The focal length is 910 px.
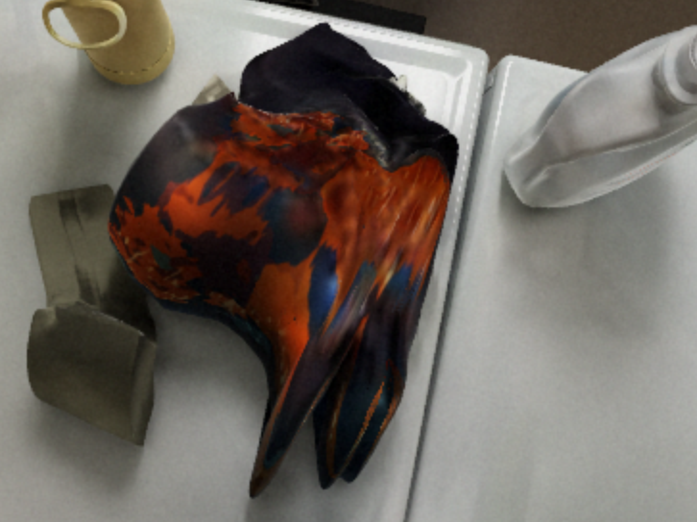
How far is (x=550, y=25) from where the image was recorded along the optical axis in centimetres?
222.9

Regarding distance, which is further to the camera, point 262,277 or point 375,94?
point 375,94

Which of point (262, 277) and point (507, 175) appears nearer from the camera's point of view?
point (262, 277)

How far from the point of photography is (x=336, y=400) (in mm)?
849

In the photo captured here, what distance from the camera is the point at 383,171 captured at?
86.4 cm

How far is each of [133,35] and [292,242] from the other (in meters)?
0.26

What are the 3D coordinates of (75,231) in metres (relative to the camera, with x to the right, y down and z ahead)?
(-0.284, -0.030, 0.952)

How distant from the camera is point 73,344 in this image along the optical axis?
2.655ft

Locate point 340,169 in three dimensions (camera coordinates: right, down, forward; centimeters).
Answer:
(-0.7, -8.3, 84.0)

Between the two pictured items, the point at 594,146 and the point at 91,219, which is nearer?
the point at 594,146

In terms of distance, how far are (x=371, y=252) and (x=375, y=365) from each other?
4.05 inches

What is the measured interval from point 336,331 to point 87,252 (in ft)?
1.00

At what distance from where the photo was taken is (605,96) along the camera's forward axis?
0.77 metres

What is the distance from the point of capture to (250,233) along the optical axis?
0.79 metres

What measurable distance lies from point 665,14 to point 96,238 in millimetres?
1758

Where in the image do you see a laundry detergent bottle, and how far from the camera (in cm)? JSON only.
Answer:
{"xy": [588, 141], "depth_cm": 77.7}

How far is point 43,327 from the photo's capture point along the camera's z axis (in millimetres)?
825

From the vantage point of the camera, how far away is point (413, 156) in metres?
0.89
